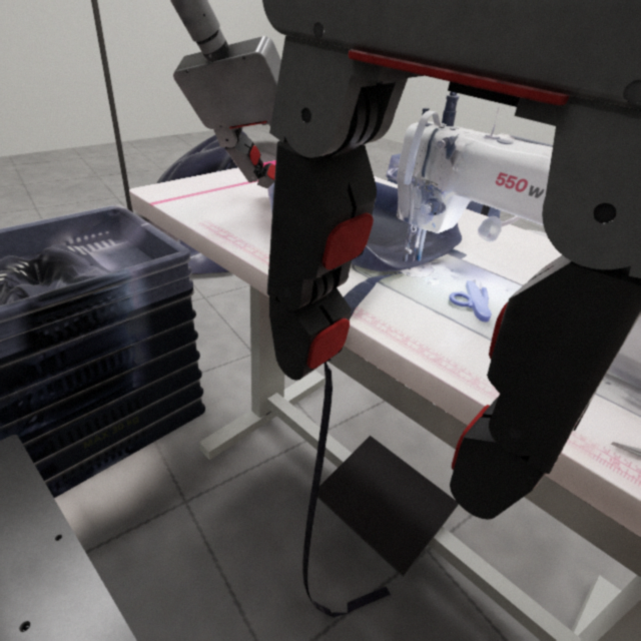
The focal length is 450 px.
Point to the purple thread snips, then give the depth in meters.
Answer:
(485, 314), 0.624 meters

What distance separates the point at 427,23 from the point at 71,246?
4.395ft

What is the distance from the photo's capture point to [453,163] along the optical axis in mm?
596

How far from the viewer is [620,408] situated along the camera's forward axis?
0.508 meters

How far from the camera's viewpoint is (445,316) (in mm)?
632

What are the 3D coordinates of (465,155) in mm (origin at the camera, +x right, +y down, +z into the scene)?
(186, -212, 579)

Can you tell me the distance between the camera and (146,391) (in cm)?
124.2

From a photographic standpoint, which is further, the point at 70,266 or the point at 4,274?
the point at 70,266

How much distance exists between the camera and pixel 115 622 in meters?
0.606

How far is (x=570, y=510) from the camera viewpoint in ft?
2.716

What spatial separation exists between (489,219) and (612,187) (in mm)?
521

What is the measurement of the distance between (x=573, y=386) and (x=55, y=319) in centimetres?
102.8

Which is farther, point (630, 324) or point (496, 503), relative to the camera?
point (496, 503)

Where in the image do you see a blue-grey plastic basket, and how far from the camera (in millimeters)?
[139, 273], 1049 millimeters

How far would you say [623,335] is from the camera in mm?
142

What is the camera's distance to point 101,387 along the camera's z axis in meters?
1.129

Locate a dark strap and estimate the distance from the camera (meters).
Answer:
(372, 596), 1.035 meters

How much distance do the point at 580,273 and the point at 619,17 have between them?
0.068 meters

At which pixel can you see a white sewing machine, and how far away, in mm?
(475,175), 578 mm

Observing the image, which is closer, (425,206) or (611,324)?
(611,324)

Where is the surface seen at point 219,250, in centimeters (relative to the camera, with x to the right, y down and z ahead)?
(-17.1, -11.8, 76.4)
